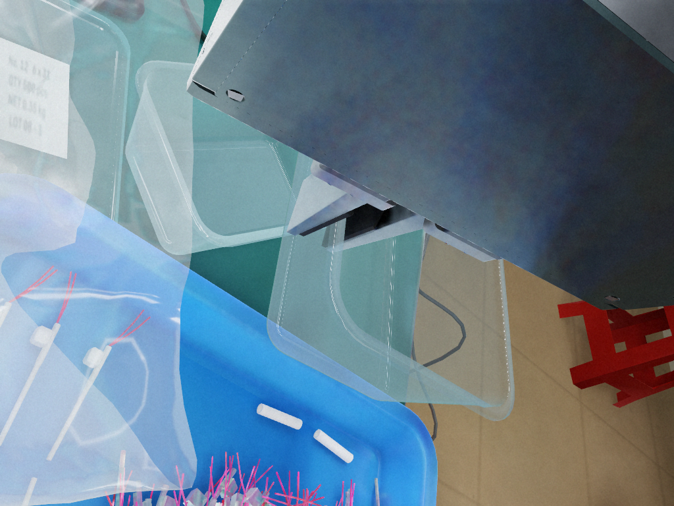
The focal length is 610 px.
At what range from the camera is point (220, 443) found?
1.125 ft

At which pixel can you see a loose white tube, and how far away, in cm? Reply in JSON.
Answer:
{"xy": [291, 420], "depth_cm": 37.5}

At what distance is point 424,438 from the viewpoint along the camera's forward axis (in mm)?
412

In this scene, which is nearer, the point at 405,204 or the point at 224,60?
the point at 224,60

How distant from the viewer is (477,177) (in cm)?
14.3

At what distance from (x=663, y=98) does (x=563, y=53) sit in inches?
0.76

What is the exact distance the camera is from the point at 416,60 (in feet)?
0.362

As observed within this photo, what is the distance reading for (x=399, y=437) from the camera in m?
0.413

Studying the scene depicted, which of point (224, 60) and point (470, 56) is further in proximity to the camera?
point (224, 60)

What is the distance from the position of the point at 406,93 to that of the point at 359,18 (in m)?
0.021

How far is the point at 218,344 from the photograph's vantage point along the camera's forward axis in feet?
1.168

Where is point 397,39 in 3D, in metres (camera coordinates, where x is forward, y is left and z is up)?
(0.106, -0.011, 0.037)

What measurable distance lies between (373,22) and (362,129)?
1.39 inches

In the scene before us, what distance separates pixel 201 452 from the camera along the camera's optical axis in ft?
1.092

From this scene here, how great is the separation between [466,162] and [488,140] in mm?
11

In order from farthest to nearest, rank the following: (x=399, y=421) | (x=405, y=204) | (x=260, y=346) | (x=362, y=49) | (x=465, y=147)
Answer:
(x=399, y=421) > (x=260, y=346) > (x=405, y=204) > (x=465, y=147) > (x=362, y=49)

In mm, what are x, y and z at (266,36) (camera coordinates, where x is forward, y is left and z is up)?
(116, 14, 41)

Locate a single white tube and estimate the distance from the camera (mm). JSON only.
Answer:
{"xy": [326, 438], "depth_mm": 388}

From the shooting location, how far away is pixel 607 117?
11.1cm
